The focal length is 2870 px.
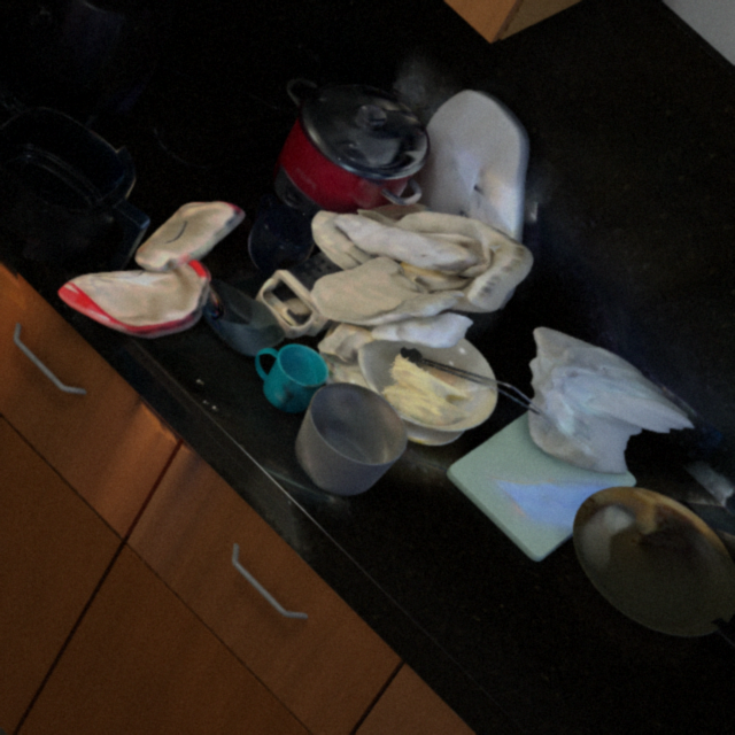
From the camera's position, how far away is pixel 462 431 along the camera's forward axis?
401.9 centimetres

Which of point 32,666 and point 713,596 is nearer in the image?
point 713,596

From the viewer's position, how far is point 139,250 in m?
3.987

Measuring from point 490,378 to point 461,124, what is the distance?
0.387 metres

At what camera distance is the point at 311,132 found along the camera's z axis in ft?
13.512

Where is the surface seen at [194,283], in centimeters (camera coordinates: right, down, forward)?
(-24.0, -11.7, 399.6)

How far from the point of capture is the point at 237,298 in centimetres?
402.5

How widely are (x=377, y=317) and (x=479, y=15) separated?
48.7cm

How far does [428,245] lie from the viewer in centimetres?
410.1

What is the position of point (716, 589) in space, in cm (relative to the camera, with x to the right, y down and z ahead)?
(49.0, 31.2, 403.8)

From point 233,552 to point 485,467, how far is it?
37.3cm

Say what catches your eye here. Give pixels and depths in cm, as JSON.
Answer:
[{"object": "frying pan", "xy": [664, 573], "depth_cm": 403.2}, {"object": "teal mug", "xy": [291, 395], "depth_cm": 391.5}, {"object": "white plastic bag", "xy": [595, 393], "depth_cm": 405.0}, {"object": "black air fryer basket", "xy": [40, 194], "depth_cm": 402.4}]

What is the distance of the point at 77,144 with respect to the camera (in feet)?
13.231

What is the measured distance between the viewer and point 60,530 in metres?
4.162

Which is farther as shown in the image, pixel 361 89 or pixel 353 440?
pixel 361 89

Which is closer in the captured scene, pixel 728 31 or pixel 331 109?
pixel 728 31

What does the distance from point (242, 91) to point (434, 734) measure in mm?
1078

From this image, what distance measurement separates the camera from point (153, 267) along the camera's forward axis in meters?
3.984
